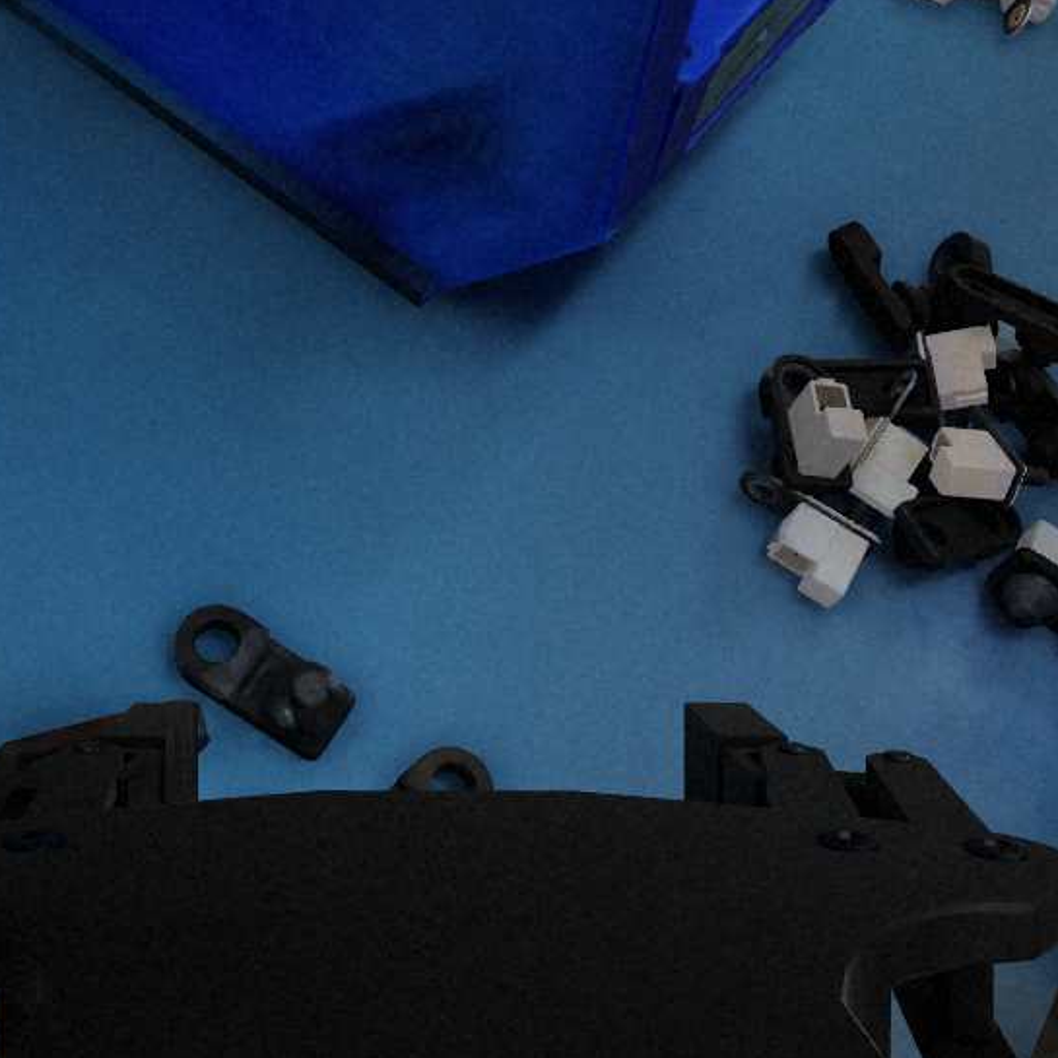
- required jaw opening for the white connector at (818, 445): 0.027 metres
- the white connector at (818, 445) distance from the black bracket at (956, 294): 0.086 metres
